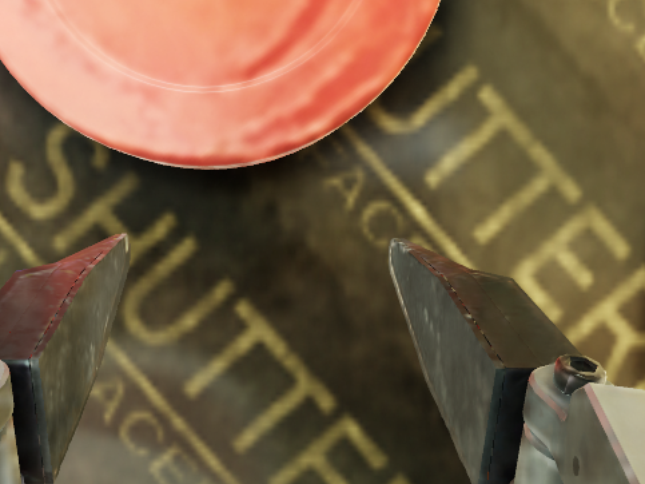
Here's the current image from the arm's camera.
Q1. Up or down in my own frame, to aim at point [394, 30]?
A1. up

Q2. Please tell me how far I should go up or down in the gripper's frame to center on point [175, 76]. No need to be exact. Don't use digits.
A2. three centimetres up

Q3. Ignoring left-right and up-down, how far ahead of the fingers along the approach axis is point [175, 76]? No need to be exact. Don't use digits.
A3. three centimetres

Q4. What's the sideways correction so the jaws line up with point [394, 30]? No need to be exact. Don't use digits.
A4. three centimetres right

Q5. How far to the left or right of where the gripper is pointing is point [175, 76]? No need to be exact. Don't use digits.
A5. two centimetres left

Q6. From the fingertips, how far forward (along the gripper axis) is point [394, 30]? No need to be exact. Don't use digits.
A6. three centimetres

